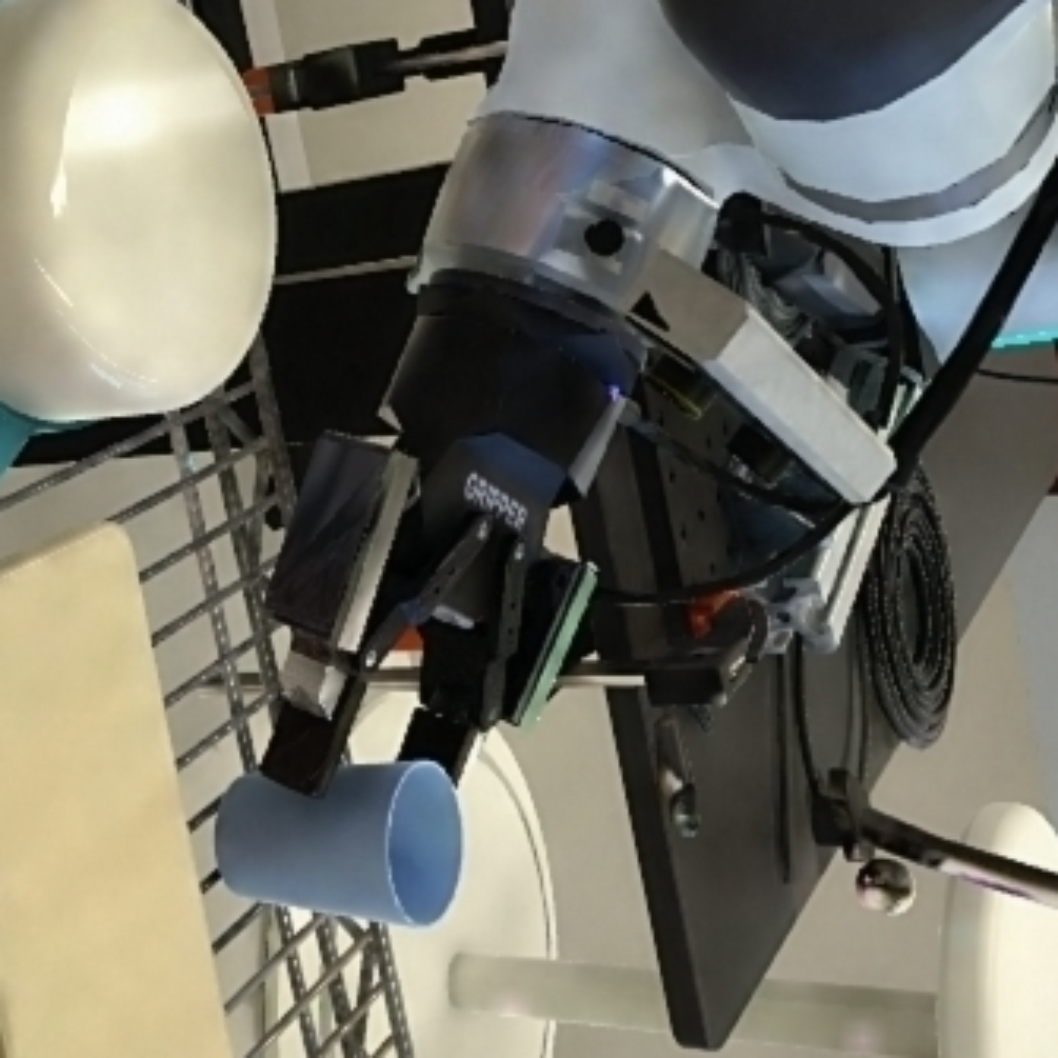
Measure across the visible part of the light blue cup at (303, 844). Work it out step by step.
True span ~ 7.8 cm
Edge pixels: (214, 844), (464, 844)
Span in the image = 464 - 214 = 250 px
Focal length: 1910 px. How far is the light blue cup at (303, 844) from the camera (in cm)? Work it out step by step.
Distance from the camera = focal length * true span / span in the image = 1910 * 7.8 / 250 = 59.6 cm
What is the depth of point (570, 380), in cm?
59.6
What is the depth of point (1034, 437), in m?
1.527
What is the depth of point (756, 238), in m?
0.834
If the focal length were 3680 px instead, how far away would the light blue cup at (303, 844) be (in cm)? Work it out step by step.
Distance from the camera = focal length * true span / span in the image = 3680 * 7.8 / 250 = 114.8 cm
